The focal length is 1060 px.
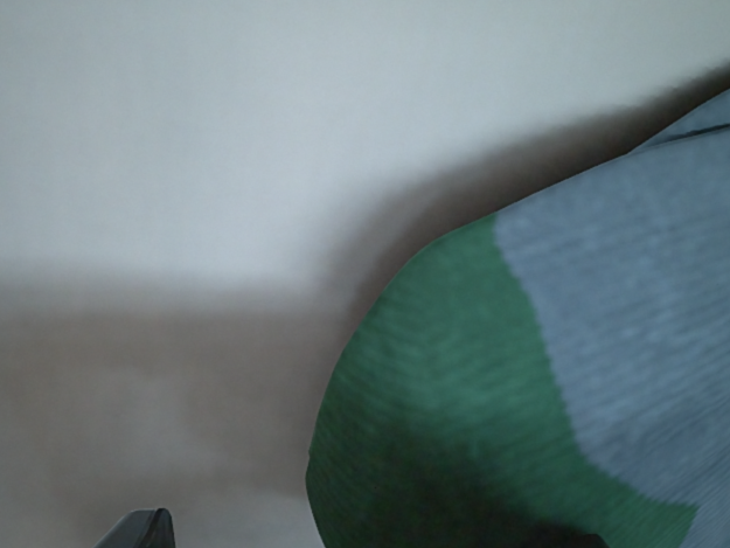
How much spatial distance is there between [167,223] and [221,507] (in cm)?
6.2

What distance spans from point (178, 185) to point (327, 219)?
0.016m

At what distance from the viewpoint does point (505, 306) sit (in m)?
0.095

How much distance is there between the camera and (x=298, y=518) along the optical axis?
0.162 m

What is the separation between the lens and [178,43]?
9.4 centimetres

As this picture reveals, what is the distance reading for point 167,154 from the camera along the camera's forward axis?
0.104 metres

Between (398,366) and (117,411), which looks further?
(117,411)

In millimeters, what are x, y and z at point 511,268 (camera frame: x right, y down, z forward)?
(13, -1, 95)

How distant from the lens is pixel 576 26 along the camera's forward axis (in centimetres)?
9.3

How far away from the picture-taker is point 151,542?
0.108 meters

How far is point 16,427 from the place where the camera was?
142 millimetres

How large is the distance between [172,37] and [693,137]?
46 millimetres

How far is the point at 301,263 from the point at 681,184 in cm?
4.3

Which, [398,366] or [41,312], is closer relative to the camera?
[398,366]

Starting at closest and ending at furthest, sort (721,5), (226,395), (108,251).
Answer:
(721,5) → (108,251) → (226,395)

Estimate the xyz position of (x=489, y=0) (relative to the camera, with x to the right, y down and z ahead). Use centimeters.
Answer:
(1.1, -2.3, 9.1)

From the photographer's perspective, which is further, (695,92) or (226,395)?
(226,395)

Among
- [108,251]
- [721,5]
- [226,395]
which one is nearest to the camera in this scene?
[721,5]

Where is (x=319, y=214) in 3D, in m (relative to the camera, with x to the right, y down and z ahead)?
(-0.005, -0.006, 0.111)

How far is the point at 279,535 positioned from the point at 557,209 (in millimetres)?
92

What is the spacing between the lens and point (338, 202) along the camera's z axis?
0.359 ft

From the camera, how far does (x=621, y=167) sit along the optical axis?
92mm

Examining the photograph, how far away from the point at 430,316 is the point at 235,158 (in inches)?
1.00
